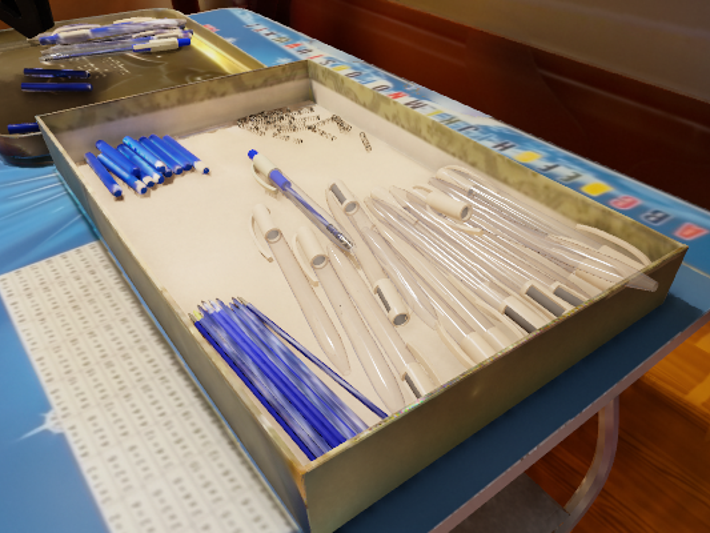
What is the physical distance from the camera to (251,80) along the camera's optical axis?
441 mm

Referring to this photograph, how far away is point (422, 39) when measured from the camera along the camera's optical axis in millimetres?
1027

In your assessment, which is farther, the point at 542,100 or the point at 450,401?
the point at 542,100

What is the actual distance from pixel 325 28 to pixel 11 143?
3.171 ft

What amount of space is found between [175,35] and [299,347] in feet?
1.458

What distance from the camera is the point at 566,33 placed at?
819 millimetres

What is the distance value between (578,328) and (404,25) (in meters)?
0.929

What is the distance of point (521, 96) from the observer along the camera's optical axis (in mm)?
904

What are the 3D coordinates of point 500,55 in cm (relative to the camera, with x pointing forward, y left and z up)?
(90.8, -22.3, 32.4)

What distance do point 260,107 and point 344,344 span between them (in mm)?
258

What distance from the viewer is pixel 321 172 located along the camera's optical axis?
0.387 meters

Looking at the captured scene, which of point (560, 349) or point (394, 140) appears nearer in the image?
point (560, 349)

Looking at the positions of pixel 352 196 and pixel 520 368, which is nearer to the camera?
pixel 520 368

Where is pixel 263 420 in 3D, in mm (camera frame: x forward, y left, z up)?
(191, 30, -50)

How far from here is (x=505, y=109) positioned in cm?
93.9

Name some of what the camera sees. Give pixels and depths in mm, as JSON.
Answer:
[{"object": "small blue cylinder", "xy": [105, 179], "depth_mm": 363}, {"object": "beige pen component", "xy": [418, 383], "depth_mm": 236}, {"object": "blue ink refill", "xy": [307, 380], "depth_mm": 245}]

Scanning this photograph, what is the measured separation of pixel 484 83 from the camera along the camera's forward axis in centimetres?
95.3

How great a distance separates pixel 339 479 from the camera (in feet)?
0.616
